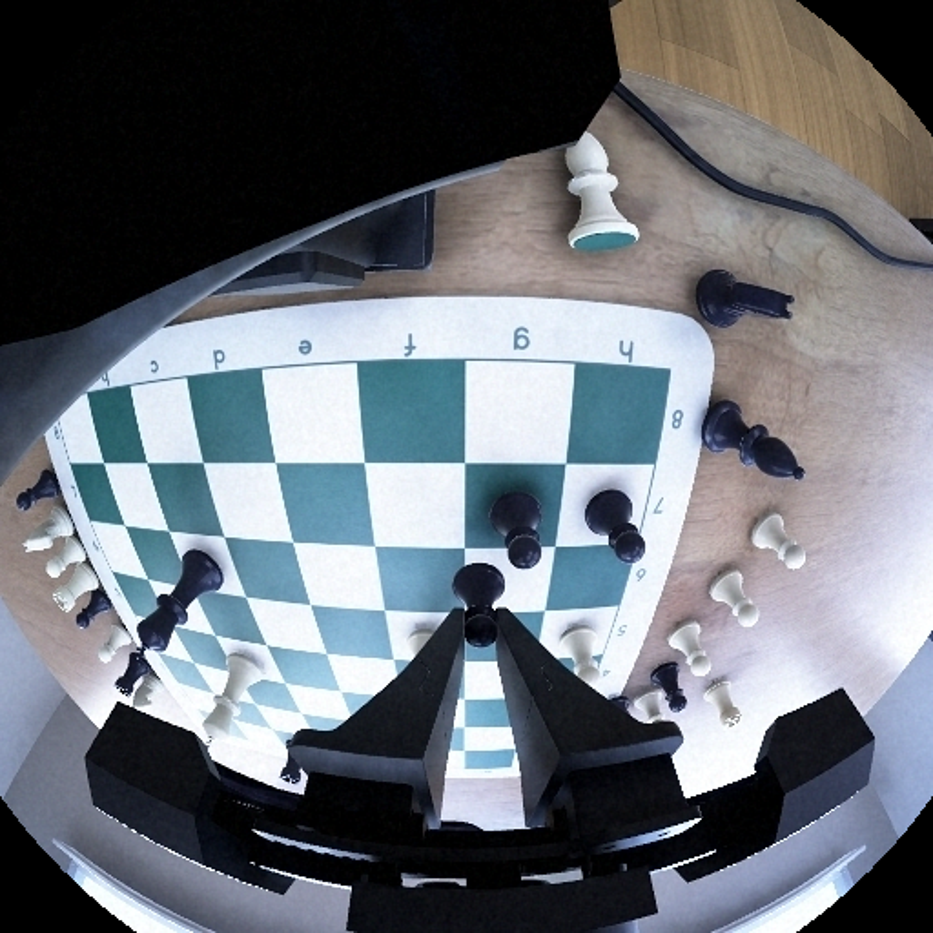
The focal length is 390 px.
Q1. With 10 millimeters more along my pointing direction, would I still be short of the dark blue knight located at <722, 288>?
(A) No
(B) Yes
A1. B

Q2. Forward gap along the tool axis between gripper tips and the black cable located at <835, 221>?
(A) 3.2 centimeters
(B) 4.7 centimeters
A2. A

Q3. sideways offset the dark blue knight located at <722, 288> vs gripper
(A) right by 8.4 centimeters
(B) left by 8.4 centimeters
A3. A

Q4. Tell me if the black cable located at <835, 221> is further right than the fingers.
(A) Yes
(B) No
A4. A

